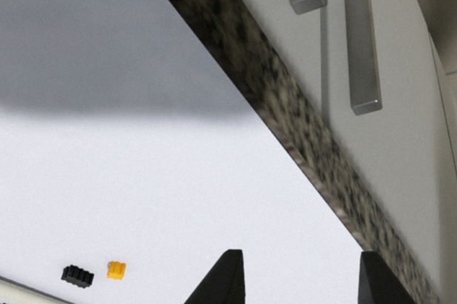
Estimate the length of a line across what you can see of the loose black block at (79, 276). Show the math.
Real size ≈ 1.4 cm
Edge pixels: (63, 270), (92, 282)
Apparent size = √((92 - 63)² + (282 - 270)²) = 31 px
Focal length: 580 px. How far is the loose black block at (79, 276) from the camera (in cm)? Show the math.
Depth = focal length · real size / apparent size = 580 · 1.4 / 31 = 26.2 cm
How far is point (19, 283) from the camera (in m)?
0.29
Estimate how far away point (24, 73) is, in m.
0.17
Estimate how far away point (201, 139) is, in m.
0.20
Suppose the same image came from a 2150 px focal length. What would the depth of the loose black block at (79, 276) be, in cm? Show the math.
Depth = focal length · real size / apparent size = 2150 · 1.4 / 31 = 97.1 cm
